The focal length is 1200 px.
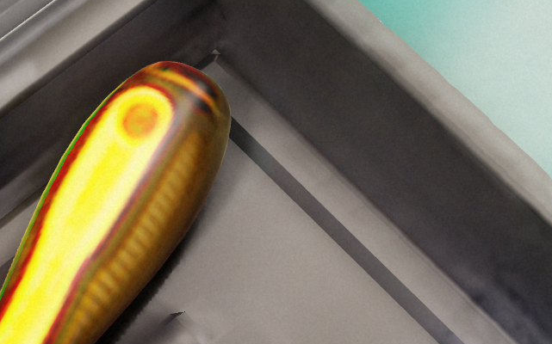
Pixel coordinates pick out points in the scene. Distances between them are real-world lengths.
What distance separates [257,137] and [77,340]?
74 millimetres

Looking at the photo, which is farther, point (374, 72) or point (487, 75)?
point (487, 75)

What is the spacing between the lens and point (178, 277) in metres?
0.292

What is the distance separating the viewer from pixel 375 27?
0.919 ft

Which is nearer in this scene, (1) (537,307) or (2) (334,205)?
(1) (537,307)

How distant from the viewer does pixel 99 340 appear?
285 millimetres

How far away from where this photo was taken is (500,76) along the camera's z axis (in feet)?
1.069

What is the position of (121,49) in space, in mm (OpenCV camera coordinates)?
(-37, -29, 287)

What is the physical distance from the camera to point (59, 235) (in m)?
0.262

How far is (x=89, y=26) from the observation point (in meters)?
0.280

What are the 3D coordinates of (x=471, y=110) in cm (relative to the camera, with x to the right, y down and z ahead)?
(4.5, -1.4, 27.3)

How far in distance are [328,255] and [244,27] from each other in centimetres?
6.1

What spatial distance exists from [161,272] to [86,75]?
2.01 inches

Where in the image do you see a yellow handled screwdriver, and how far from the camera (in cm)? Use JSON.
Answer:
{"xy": [58, 268], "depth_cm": 25.9}

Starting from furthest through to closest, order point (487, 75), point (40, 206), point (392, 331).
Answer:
point (487, 75), point (392, 331), point (40, 206)

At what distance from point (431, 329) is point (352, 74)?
0.213ft

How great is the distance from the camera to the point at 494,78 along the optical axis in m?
0.325

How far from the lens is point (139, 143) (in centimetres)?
27.0
